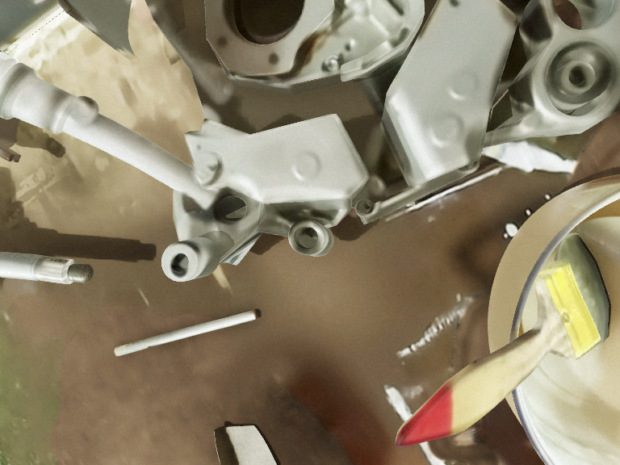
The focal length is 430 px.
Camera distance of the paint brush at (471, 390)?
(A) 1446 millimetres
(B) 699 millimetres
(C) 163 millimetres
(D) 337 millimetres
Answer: C
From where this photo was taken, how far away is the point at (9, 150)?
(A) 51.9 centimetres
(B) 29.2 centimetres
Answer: B
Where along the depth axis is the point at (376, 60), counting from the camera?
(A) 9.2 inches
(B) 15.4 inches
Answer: A
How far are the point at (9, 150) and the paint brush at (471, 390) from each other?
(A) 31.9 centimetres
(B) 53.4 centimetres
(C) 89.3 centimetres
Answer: A
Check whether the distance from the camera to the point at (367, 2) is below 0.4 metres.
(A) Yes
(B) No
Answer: A
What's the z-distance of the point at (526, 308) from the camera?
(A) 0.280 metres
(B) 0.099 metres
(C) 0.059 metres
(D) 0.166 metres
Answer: A
